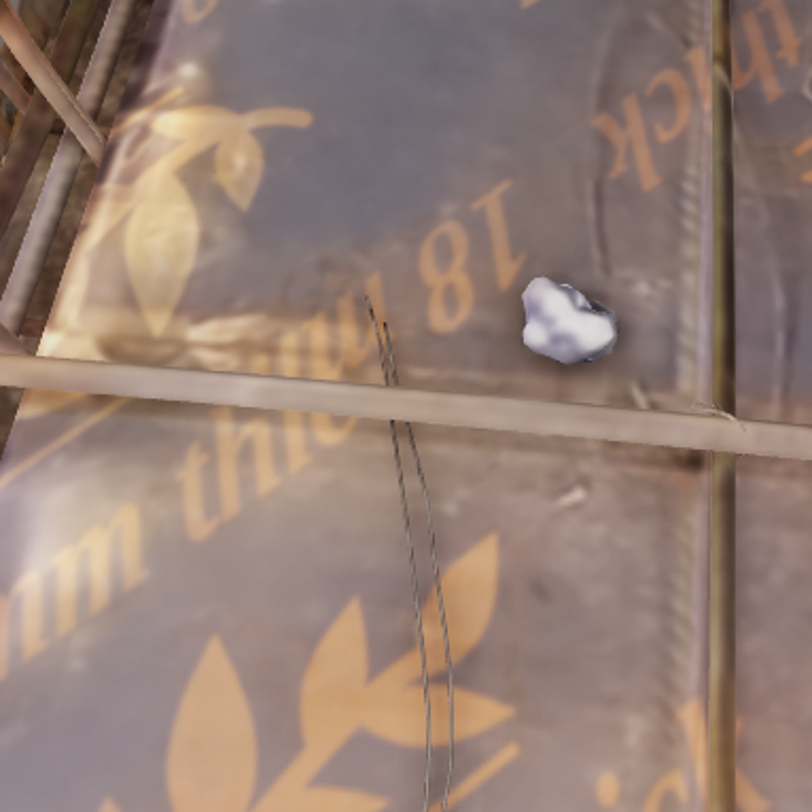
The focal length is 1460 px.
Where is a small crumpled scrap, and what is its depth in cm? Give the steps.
Location: (545, 333)
Edges: (523, 304), (613, 349)
Size in the image = sqrt((613 - 523)**2 + (349 - 304)**2) = 101 px
True size ~ 3.5 cm
Distance from the camera = focal length * true size / size in the image = 1460 * 3.5 / 101 = 50.6 cm
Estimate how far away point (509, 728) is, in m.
0.446
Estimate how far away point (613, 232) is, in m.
0.531
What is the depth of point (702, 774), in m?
0.436
